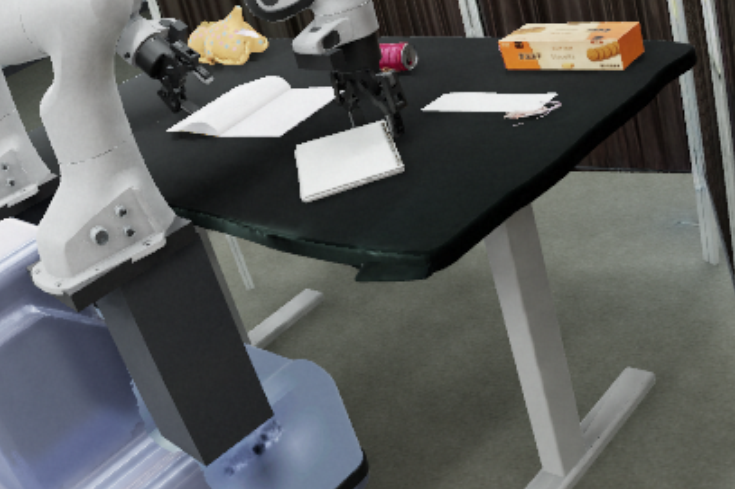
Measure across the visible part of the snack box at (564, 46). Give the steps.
True size ≈ 24.3 cm
Edge pixels: (498, 46), (642, 46)
Apparent size = 642 − 498 = 144 px
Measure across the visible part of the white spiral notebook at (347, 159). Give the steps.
True size ≈ 14.9 cm
Edge pixels: (298, 174), (395, 146)
Apparent size = √((395 − 298)² + (174 − 146)²) = 101 px
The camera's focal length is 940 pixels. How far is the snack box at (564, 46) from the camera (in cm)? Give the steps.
Distance from the camera = focal length × true size / apparent size = 940 × 24.3 / 144 = 158.6 cm
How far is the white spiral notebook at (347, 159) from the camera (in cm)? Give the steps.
Distance from the camera = focal length × true size / apparent size = 940 × 14.9 / 101 = 138.7 cm
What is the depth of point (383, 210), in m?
1.186
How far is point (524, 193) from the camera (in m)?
1.167
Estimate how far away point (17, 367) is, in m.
1.233
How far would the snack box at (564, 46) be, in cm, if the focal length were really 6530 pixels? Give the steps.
Distance from the camera = focal length × true size / apparent size = 6530 × 24.3 / 144 = 1101.9 cm
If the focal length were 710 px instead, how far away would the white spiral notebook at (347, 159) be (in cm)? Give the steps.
Distance from the camera = focal length × true size / apparent size = 710 × 14.9 / 101 = 104.7 cm
